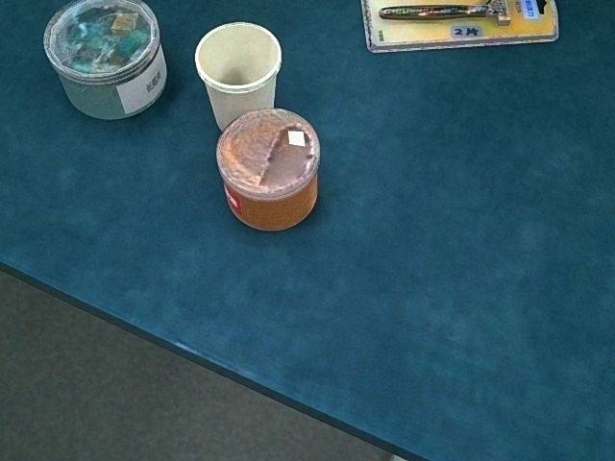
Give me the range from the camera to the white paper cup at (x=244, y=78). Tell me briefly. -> Estimated at 74.6 centimeters.
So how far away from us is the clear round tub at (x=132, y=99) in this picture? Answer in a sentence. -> That's 73.0 centimeters.
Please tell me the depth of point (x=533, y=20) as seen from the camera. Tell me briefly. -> Maybe 79.8 centimeters.
